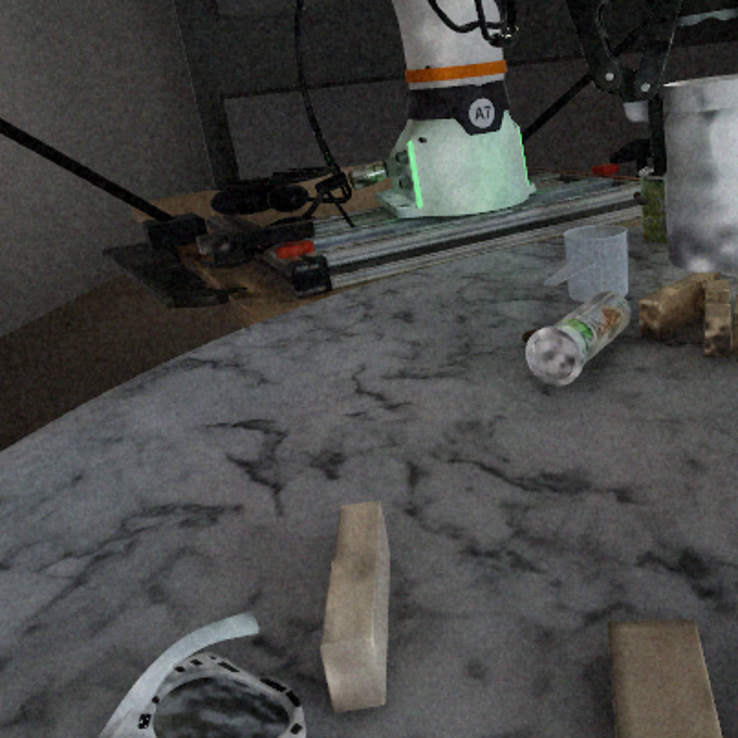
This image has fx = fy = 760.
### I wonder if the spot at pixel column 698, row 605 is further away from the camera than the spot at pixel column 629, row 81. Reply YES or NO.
NO

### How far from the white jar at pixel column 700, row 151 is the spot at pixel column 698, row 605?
223 mm

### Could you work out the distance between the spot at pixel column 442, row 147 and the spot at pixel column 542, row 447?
563 mm

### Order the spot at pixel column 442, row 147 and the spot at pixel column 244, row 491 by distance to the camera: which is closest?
The spot at pixel column 244, row 491

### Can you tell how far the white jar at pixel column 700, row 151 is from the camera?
352 mm

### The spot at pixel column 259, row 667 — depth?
257 mm

